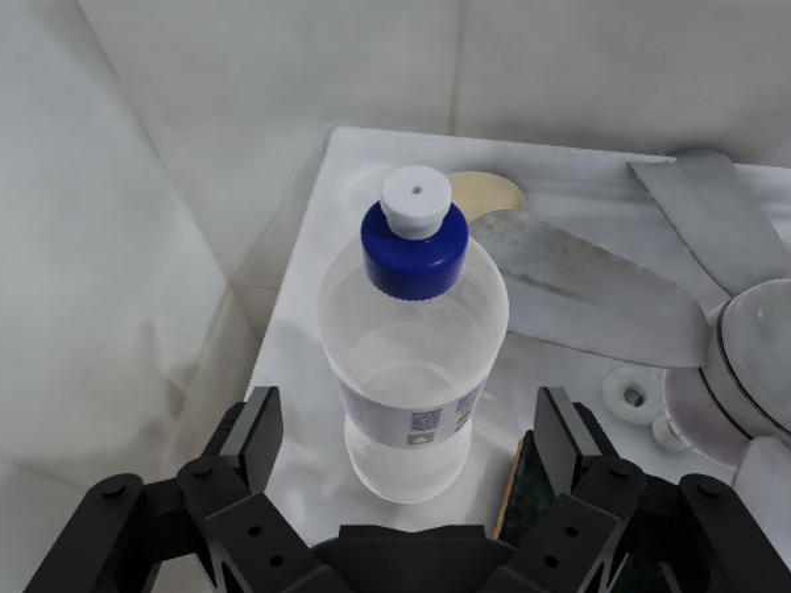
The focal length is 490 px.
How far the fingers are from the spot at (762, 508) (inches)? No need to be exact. 7
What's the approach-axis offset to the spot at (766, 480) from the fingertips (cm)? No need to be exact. 3
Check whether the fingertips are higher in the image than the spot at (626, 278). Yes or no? no
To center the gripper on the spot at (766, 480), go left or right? right
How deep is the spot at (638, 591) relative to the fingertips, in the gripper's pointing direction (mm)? 7
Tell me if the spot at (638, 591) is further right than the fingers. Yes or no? yes
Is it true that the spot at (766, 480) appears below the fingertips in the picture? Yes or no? yes
